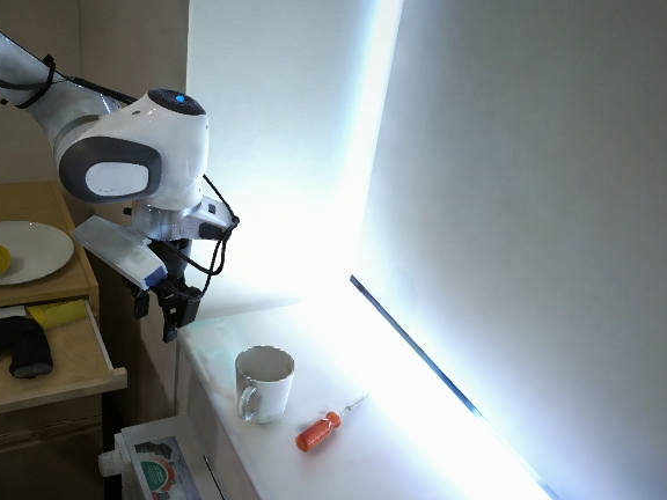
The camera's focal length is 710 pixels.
Input: Which is farther away in this picture, the white plate at (30, 241) or the white mug at (262, 403)?
Output: The white plate
Input: So how far away from us is the yellow paper note at (41, 313) in this picture in m?
Output: Around 1.45 metres
Input: Estimate the camera's range to pixel (193, 404). (Unit: m)
Output: Around 1.35 metres
